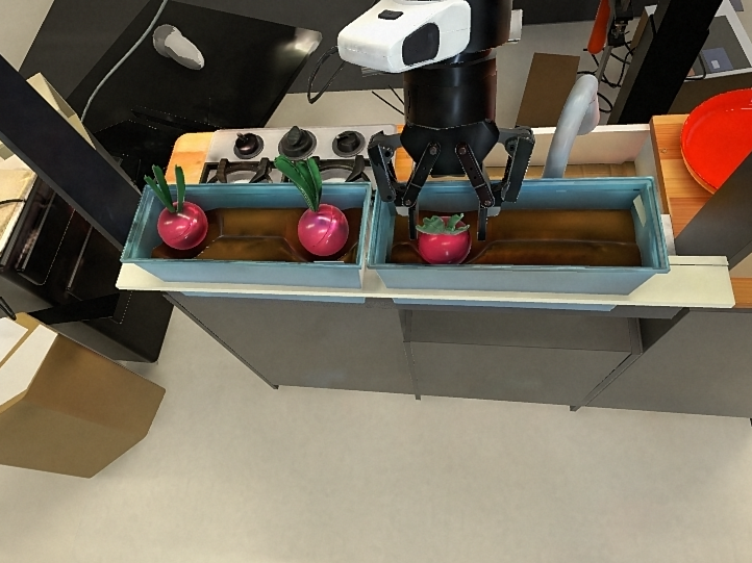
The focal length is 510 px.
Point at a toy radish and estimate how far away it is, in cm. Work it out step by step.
Pixel: (314, 231)
Opposite edges: (300, 161), (331, 254)
Size in pixels = √((331 - 300)² + (254 - 161)²) = 98 px
Actual size ≈ 10.2 cm
Depth = focal length × actual size / size in pixels = 510 × 10.2 / 98 = 53.1 cm
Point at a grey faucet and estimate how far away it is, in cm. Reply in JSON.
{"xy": [580, 104], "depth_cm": 45.9}
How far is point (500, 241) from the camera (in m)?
0.492
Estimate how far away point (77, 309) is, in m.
0.953
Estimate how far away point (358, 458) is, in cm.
112.1
